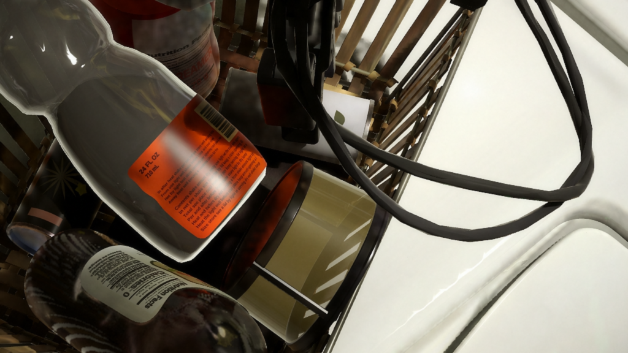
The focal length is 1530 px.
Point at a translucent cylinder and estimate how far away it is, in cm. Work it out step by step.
Location: (319, 256)
Opposite edges: (261, 323), (348, 183)
Apparent size = sqrt((348 - 261)^2 + (323 - 183)^2) = 165 px
Physical size: about 8.5 cm
Depth = focal length * physical size / apparent size = 1530 * 8.5 / 165 = 78.8 cm
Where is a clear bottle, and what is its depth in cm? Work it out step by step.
Location: (182, 157)
Opposite edges: (69, 159), (158, 61)
Apparent size = sqrt((158 - 69)^2 + (159 - 61)^2) = 132 px
Physical size: about 7.3 cm
Depth = focal length * physical size / apparent size = 1530 * 7.3 / 132 = 84.6 cm
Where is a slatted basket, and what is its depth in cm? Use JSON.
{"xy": [462, 37], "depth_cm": 86.2}
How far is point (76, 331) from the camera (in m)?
0.795
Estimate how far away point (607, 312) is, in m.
0.923
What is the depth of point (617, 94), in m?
0.953
